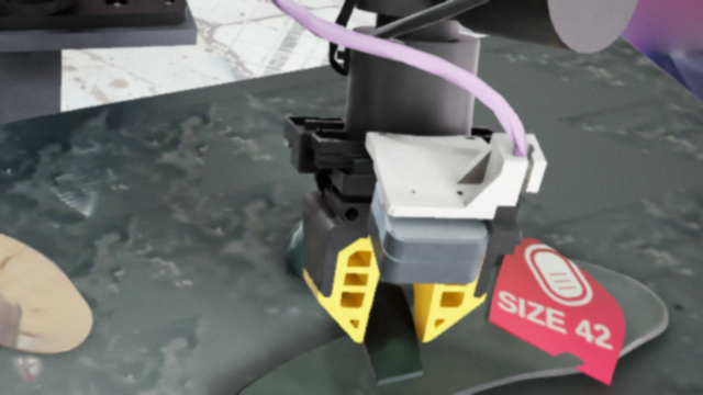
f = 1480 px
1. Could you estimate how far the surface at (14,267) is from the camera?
Roughly 77.0cm from the viewpoint.
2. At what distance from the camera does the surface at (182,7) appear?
Close to 95.3cm.
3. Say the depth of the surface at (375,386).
Its depth is about 71.9cm.
